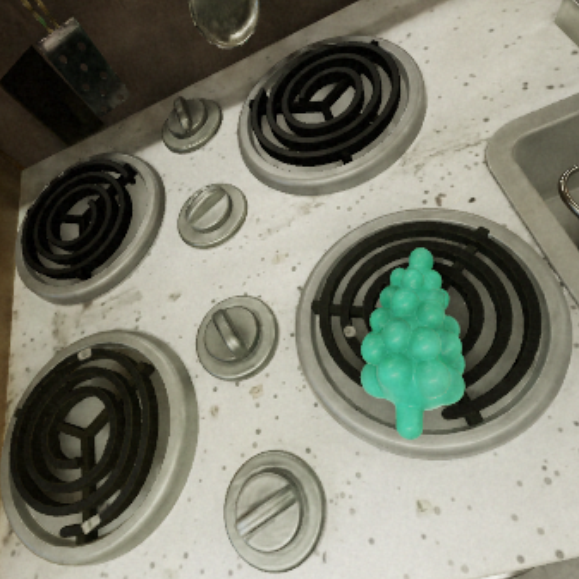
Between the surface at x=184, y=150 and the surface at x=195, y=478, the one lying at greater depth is the surface at x=184, y=150.
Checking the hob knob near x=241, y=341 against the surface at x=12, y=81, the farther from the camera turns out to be the surface at x=12, y=81.
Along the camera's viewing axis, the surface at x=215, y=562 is 180 millimetres out.
